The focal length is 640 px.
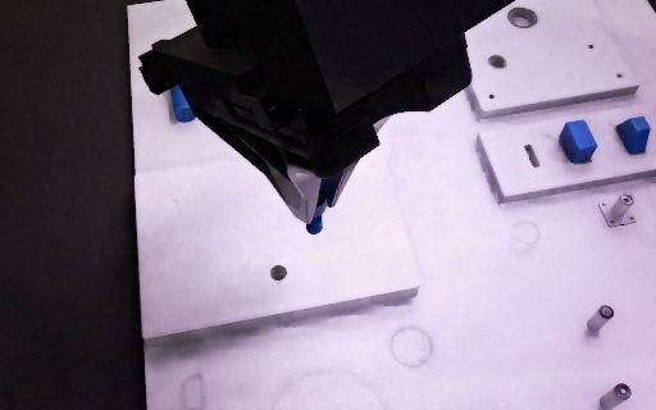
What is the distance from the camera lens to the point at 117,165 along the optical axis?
16.28 inches

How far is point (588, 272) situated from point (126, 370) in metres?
0.263

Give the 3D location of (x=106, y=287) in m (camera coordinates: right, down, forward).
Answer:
(-0.128, 0.048, 0.369)

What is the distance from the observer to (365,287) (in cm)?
34.5

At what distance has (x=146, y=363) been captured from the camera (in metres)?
0.339

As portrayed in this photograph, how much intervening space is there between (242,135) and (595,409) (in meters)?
0.228

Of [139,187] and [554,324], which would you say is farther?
[139,187]

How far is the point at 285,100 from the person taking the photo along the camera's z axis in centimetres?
17.0

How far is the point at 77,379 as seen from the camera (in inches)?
13.44

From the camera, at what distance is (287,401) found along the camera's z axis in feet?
1.075

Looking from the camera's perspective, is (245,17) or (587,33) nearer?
(245,17)

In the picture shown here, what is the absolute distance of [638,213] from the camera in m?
0.384

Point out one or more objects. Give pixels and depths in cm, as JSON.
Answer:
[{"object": "small blue block", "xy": [631, 136], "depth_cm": 39.1}]

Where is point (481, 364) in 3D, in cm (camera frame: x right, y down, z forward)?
(8.1, 8.4, 33.7)

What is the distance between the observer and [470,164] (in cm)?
40.3

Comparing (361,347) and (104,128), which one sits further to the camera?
(104,128)

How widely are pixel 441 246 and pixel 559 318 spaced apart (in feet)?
0.246

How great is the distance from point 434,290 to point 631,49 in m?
0.242
